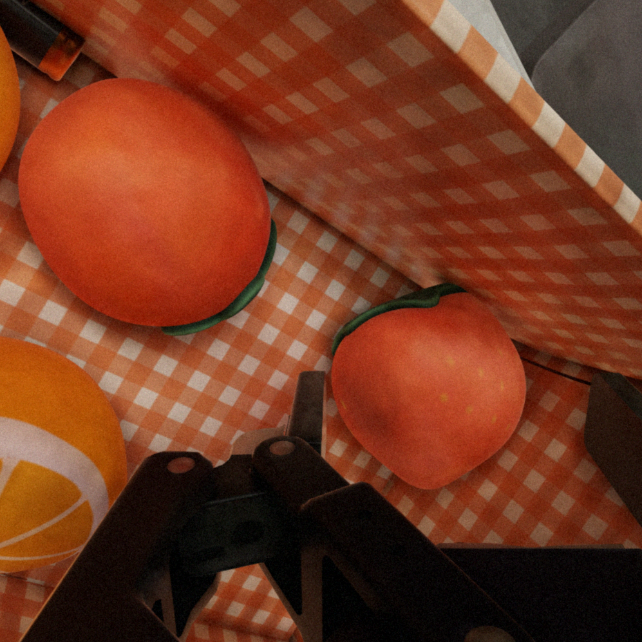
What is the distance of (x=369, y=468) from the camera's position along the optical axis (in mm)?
207

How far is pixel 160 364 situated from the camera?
0.170 meters

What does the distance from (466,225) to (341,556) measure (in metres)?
0.071

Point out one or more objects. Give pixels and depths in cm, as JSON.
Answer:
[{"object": "red fruit toy", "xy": [436, 362], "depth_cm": 14.7}]

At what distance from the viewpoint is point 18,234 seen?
0.147m

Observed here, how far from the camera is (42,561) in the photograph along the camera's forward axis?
0.438ft

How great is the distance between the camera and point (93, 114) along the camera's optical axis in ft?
0.361

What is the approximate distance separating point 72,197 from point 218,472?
57mm

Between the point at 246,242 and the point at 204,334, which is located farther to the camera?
the point at 204,334

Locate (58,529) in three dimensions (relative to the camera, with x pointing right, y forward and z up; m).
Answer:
(-0.053, 0.128, -0.042)

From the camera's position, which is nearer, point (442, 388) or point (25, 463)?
point (25, 463)

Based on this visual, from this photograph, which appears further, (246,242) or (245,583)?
(245,583)

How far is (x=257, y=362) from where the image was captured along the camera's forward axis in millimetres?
182

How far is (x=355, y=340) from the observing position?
15.8 cm

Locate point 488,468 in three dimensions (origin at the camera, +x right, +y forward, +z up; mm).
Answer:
(50, 191, -44)

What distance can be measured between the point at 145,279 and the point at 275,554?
0.057m

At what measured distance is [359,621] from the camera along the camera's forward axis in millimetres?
85

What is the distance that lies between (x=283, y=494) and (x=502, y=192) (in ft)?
0.209
